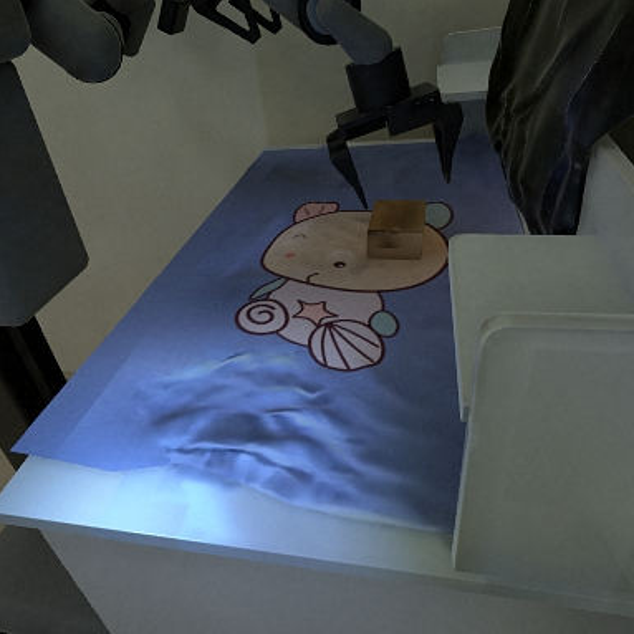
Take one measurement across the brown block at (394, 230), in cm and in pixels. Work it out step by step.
Physical size: about 6.1 cm
Opposite edges: (367, 230), (423, 230)
Size in pixels = 423 - 367 = 56 px
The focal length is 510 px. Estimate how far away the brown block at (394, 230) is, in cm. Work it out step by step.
Distance = focal length * physical size / size in pixels = 510 * 6.1 / 56 = 55.6 cm
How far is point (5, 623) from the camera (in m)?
0.86
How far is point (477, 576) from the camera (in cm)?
29.5
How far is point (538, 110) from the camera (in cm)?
49.8
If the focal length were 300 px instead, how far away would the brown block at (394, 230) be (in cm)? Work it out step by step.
Distance = focal length * physical size / size in pixels = 300 * 6.1 / 56 = 32.7 cm
